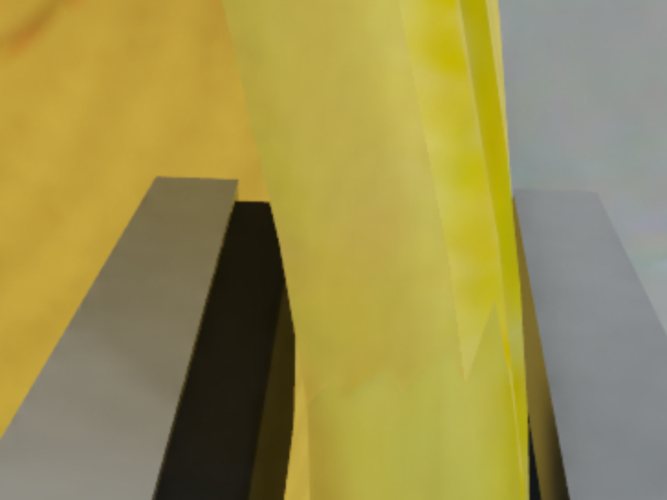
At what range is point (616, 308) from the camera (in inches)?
2.69

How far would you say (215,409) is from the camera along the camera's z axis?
6.0 centimetres

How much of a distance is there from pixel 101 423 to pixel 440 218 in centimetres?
1.8

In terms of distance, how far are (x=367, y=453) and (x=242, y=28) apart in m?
0.013

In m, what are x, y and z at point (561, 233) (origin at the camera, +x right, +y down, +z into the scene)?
(0.010, -0.001, 0.076)

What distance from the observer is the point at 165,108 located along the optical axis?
0.158m

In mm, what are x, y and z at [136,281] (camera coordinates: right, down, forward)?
(-8, 1, 70)

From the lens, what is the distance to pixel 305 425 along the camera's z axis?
123 mm

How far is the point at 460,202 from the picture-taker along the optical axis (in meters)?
0.046

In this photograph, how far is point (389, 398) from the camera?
0.047 metres

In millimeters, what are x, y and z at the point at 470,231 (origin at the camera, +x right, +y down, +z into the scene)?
(4, -1, 46)

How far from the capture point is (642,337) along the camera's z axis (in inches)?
2.58

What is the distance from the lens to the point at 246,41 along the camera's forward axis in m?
0.045

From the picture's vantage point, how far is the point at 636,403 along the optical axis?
60 millimetres
